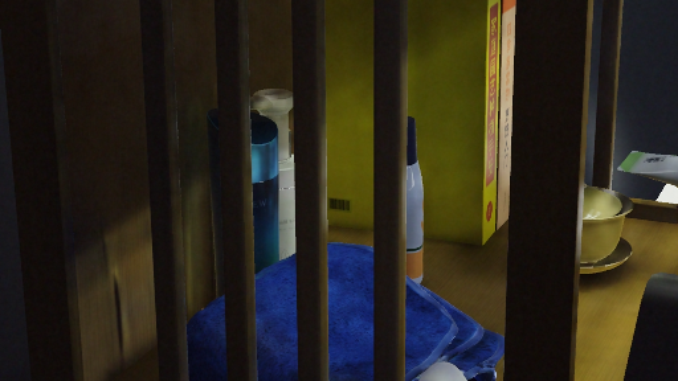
Camera-wise, the point at x=16, y=368 or the point at x=456, y=65, which is closer?
1: the point at x=456, y=65
2: the point at x=16, y=368
1
Which is farther from the spot the photo was taken from, the point at x=50, y=340 or the point at x=519, y=371?
1: the point at x=50, y=340
2: the point at x=519, y=371
1
dist the point at x=50, y=340 to the point at x=215, y=376?
1: 11.2 centimetres
2: 5.4 centimetres
3: 2.7 centimetres
4: 22.9 centimetres
1
distance camera the point at x=246, y=122
1: 86.1 centimetres
2: 325.9 centimetres
3: 167.5 centimetres
1
In three-dimensional space, how far apart are the point at x=16, y=368 and the point at x=456, y=65?
1: 169.3 centimetres
2: 37.1 centimetres
3: 61.5 centimetres
4: 102.1 centimetres
3
How far away does the point at x=215, y=376 sit from the point where this was shot?
1: 97.5 centimetres
2: 187.8 centimetres
1
